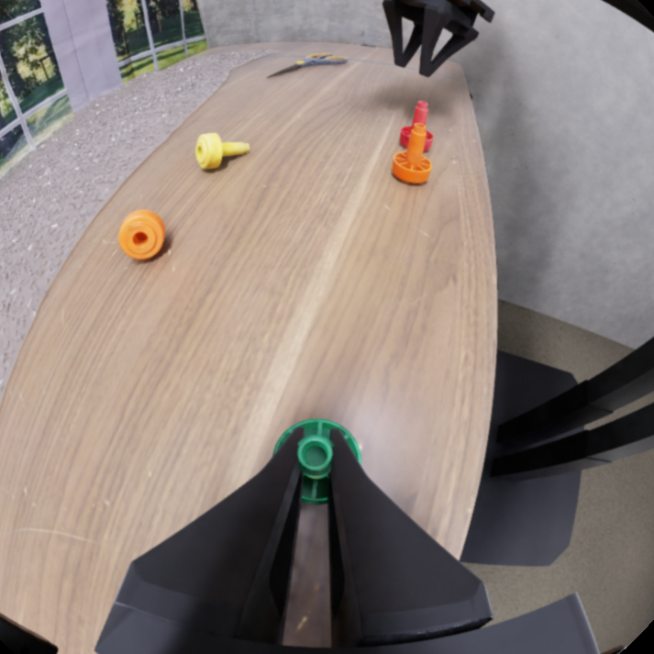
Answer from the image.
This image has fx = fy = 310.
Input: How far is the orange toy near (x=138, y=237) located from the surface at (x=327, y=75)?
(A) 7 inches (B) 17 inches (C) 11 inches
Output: B
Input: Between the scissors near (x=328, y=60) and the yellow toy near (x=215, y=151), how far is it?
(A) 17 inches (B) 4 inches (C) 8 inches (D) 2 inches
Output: A
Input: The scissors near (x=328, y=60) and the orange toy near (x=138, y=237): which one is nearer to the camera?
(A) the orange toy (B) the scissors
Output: A
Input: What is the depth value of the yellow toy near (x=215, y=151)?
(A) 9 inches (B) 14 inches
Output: A
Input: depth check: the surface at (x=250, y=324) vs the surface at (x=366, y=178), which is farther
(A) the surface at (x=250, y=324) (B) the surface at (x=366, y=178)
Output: B
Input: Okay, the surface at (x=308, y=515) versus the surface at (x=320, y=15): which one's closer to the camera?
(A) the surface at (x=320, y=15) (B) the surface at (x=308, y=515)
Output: B
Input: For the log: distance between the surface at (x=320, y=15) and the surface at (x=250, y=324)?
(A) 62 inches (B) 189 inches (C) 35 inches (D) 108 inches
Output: C
